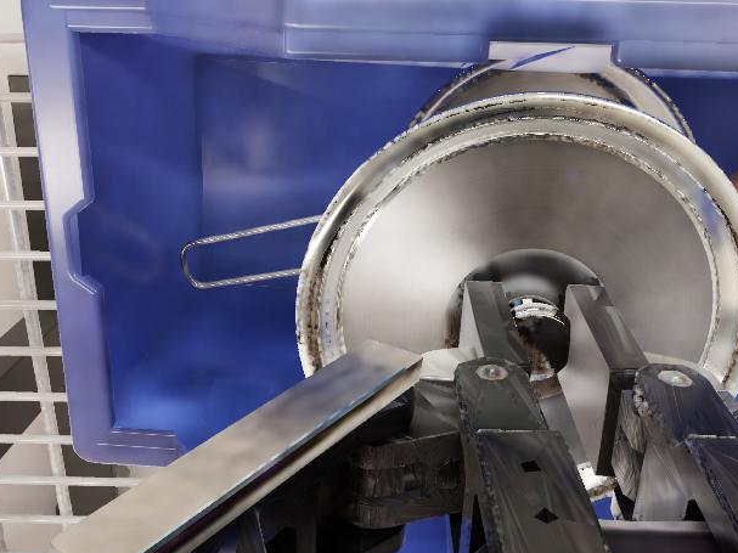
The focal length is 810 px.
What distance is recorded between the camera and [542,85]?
0.27 meters

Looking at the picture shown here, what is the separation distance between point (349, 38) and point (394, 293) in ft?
0.18

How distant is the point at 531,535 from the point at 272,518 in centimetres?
3.2

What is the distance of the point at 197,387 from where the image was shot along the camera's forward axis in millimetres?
254

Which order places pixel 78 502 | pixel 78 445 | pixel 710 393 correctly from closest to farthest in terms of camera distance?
pixel 710 393, pixel 78 445, pixel 78 502

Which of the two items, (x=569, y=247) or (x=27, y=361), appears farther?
(x=27, y=361)

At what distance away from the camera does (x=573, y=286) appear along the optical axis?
0.541 feet

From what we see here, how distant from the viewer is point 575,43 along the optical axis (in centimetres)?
14.1

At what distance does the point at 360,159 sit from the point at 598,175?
13.3 cm

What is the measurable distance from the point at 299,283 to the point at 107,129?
9.1 centimetres

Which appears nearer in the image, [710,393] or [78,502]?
[710,393]

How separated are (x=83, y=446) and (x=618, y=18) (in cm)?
18.9

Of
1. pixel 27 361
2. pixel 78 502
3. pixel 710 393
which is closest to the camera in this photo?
pixel 710 393

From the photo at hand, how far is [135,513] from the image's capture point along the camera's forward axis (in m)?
0.09

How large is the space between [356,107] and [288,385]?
97 mm

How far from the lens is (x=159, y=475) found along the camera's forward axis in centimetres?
9.3

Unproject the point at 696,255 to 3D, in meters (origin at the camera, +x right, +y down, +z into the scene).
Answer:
(0.068, -0.004, 0.168)

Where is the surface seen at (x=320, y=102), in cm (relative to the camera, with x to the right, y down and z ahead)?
(-1.7, -5.9, 27.7)

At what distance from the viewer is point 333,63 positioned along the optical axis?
27.2cm

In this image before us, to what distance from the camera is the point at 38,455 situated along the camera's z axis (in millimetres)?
1188

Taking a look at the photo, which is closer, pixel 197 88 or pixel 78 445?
pixel 78 445

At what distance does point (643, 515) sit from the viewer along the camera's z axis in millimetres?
119

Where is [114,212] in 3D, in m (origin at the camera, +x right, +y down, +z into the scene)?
(-0.073, -0.019, 0.235)
